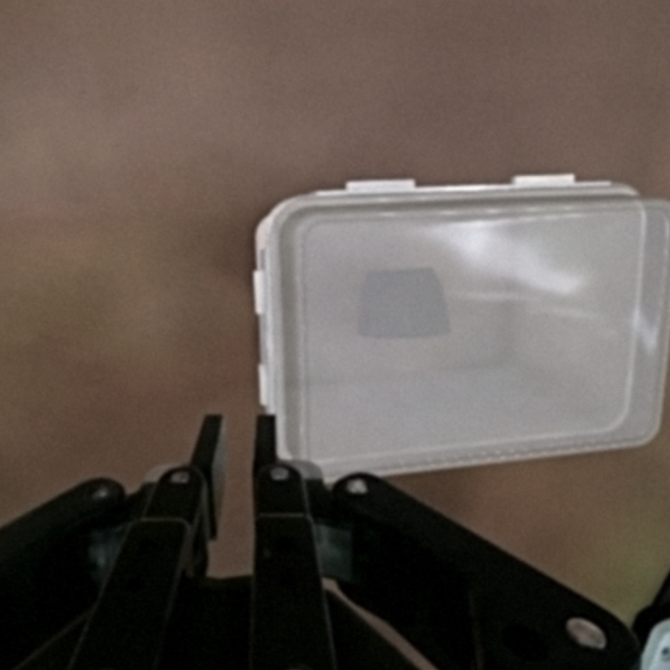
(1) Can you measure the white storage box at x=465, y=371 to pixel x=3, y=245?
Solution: 11.8in
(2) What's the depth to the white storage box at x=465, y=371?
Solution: 9.7in
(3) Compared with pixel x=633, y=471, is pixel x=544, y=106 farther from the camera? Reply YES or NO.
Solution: NO
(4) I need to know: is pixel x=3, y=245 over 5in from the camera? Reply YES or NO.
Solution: YES
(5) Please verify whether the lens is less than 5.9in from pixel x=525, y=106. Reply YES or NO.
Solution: NO
